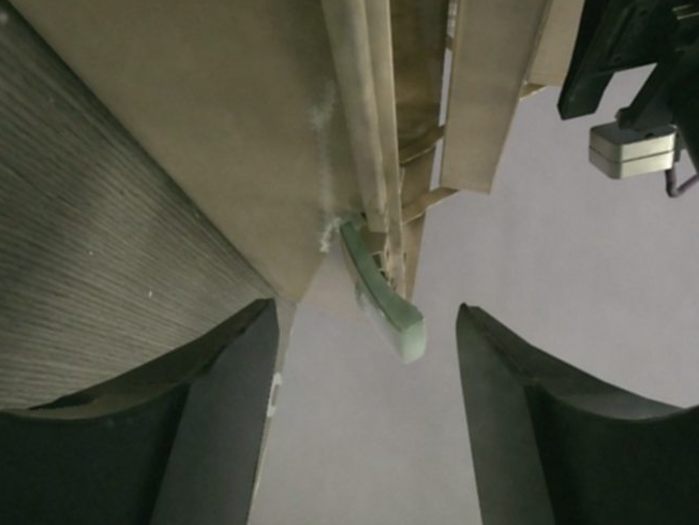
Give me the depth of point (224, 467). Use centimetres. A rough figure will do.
10 cm
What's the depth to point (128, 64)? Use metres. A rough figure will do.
0.16 m
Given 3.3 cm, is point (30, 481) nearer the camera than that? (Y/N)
N
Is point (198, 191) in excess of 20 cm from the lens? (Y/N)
Y
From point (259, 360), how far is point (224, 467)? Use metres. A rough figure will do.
0.03 m
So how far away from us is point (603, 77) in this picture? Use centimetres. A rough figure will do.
27 cm
